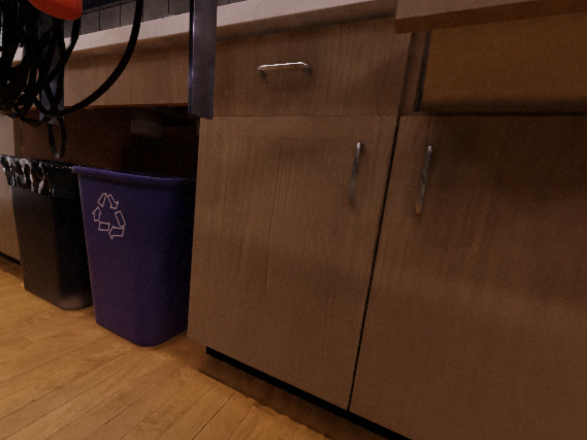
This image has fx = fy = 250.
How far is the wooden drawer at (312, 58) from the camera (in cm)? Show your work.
Physical size ≈ 15.4 cm
Opposite edges: (312, 115), (313, 27)
Size in the image = √((313 − 312)² + (115 − 27)²) = 88 px
Distance = focal length × physical size / size in the image = 250 × 15.4 / 88 = 43.8 cm
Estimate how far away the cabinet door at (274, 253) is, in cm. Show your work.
Physical size ≈ 55.9 cm
Opposite edges: (255, 368), (299, 115)
Size in the image = √((299 − 255)² + (368 − 115)²) = 257 px
Distance = focal length × physical size / size in the image = 250 × 55.9 / 257 = 54.4 cm
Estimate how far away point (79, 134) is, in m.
1.131
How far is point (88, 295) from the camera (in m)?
0.910
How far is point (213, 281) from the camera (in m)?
0.614
